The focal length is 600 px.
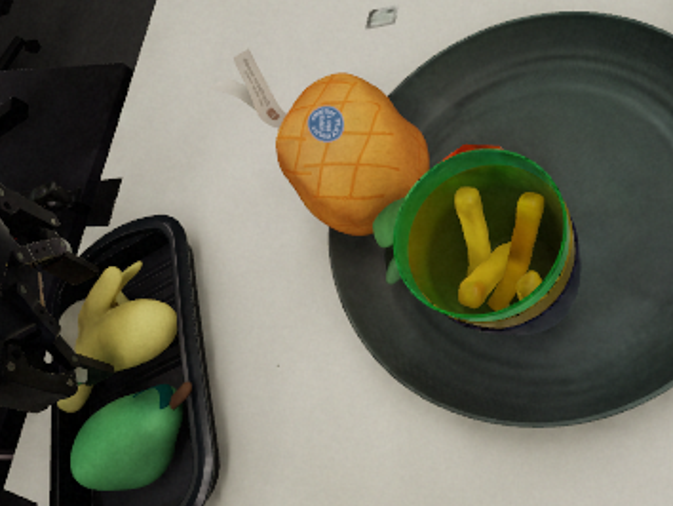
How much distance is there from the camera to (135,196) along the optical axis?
57.6 cm

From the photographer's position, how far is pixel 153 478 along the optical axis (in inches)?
17.36

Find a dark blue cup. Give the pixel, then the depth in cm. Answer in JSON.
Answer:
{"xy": [538, 322], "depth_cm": 27.7}

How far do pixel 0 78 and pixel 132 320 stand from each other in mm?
534

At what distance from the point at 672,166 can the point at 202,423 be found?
0.337 m

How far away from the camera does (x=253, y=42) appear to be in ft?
1.821

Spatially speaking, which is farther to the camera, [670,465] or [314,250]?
[314,250]

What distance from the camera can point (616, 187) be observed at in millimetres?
346

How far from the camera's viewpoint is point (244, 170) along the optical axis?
20.21 inches

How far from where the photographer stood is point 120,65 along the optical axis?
2.160ft

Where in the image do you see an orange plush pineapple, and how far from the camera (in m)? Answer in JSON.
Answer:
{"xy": [345, 172], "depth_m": 0.335}

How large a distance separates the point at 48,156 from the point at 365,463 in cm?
50.5

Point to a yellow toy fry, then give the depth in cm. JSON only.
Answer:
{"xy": [529, 231], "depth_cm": 28.8}

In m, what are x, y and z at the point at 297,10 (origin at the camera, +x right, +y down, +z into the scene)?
(-0.035, -0.223, 0.538)

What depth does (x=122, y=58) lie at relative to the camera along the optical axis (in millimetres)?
2046

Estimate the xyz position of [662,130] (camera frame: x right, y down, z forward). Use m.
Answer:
(0.191, -0.072, 0.342)

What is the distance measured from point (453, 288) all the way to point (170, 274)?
285mm

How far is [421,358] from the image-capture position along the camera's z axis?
1.219 ft

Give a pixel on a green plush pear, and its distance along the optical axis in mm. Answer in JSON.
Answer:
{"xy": [128, 461], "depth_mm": 422}

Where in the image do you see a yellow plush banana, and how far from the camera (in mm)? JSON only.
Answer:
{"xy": [109, 311], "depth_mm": 462}

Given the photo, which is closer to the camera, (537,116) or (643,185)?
(643,185)
